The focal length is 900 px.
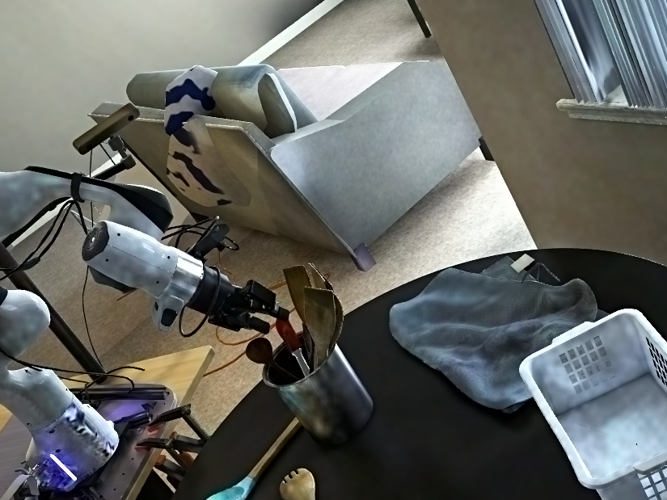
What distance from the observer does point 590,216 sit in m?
2.115

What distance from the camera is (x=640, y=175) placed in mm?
1869

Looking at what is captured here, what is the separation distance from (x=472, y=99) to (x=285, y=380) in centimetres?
93.3

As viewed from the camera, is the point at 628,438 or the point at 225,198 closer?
the point at 628,438

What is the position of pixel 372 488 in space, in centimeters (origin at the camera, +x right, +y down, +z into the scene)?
(6.2, 38.1, 142.4)

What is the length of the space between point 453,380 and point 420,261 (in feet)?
6.433

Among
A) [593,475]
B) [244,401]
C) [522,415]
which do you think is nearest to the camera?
[593,475]

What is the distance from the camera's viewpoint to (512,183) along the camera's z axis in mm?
2289

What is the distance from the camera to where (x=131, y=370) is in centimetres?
223.3

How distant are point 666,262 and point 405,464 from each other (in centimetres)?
90.9

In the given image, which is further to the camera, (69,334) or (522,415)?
(69,334)

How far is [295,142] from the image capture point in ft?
10.793

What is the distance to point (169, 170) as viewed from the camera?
343.1cm

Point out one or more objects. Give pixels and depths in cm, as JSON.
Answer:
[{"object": "grey blue cloth", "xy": [472, 308], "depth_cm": 164.6}, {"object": "wooden spatula", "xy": [323, 302], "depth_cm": 145.4}, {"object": "turquoise spoon", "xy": [231, 495], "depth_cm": 157.9}, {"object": "white plastic basket", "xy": [622, 348], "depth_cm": 130.3}, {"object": "red-headed scraper", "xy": [293, 348], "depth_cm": 157.4}, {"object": "wooden salad fork", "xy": [304, 492], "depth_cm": 148.2}]

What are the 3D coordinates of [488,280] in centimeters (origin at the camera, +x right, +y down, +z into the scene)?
(29.3, 5.8, 168.8)

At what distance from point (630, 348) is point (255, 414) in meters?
0.765

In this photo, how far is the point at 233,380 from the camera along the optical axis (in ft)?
11.235

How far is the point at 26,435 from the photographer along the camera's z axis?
2203 mm
